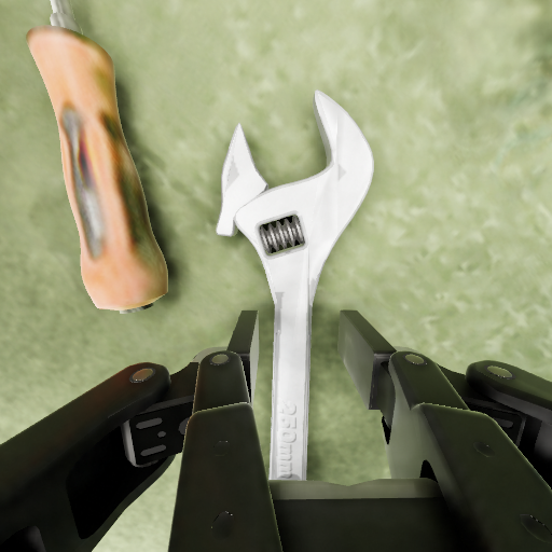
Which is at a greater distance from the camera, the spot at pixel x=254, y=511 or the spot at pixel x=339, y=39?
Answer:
spot at pixel x=339, y=39
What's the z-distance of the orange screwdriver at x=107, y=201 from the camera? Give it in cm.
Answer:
8
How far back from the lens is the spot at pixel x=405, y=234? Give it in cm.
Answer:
11
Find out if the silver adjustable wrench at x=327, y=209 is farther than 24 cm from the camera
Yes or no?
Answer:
no
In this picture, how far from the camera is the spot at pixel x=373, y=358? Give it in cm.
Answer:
7
